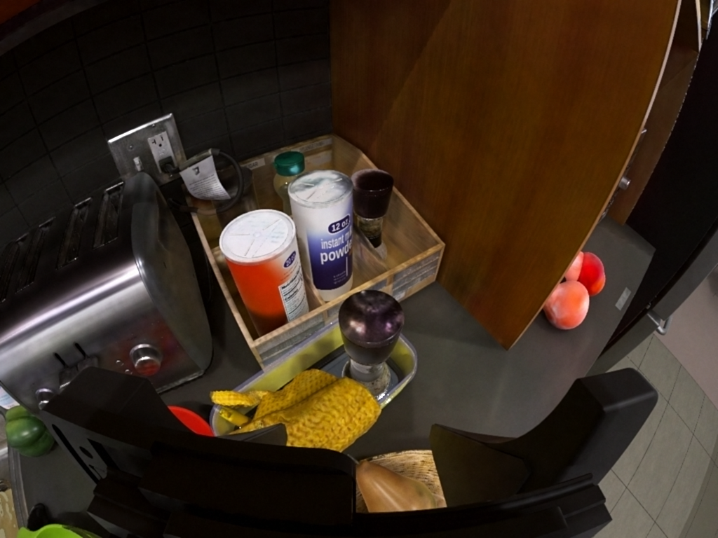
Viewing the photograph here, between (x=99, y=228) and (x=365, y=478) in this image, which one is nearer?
(x=365, y=478)

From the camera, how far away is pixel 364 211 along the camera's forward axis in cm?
43.2

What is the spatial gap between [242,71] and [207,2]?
0.437ft

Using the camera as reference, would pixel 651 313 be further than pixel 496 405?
Yes

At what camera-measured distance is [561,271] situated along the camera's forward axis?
29.3cm

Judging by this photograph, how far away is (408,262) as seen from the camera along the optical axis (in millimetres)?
420

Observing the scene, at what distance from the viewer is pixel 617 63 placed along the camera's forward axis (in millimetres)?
152

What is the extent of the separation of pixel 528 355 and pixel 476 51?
0.407m

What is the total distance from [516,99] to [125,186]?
47.6 centimetres

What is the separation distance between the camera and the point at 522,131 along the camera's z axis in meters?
0.266

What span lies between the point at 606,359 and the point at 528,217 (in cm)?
94.6

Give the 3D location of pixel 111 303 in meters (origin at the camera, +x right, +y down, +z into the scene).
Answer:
(-0.247, 0.035, 0.249)

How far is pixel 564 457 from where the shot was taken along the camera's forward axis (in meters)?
0.048

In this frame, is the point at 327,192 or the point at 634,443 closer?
the point at 327,192

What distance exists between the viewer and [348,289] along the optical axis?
479mm

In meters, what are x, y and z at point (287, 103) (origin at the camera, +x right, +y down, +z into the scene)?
(-0.126, -0.291, 0.498)

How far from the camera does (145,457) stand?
34 mm
